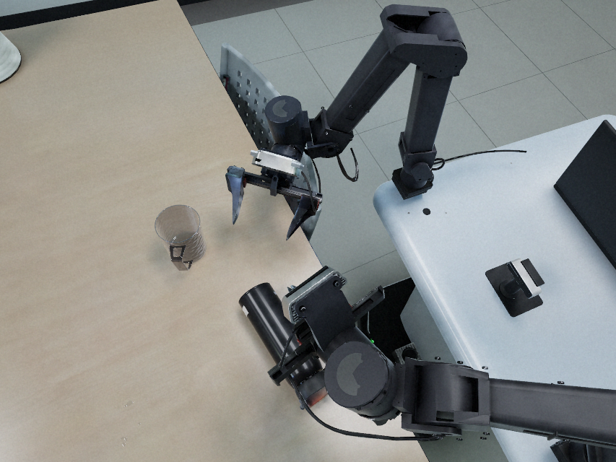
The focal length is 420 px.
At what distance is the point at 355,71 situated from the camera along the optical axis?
667 mm

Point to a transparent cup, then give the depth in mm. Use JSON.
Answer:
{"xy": [185, 232], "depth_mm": 849}

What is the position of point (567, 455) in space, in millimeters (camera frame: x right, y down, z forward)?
(434, 374, 679)

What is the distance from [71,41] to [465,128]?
5.512ft

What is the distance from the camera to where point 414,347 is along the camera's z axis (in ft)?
4.535

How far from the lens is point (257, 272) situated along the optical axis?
0.826m

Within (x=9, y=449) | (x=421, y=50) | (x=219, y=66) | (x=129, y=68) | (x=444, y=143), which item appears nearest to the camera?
(x=421, y=50)

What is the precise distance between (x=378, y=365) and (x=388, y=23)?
0.472 m

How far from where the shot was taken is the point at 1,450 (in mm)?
665

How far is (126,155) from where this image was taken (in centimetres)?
93.4

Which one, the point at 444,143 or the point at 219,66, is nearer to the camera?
the point at 444,143

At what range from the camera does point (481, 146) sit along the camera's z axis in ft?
6.579

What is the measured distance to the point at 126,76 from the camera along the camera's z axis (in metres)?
1.042

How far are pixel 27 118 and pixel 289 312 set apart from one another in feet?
2.826

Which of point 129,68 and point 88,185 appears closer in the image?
point 88,185

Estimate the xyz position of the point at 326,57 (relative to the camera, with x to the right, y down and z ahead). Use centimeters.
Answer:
(10.1, -91.5, 221.8)

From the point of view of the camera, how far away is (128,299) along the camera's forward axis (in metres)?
0.785

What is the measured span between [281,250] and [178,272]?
7.84 inches
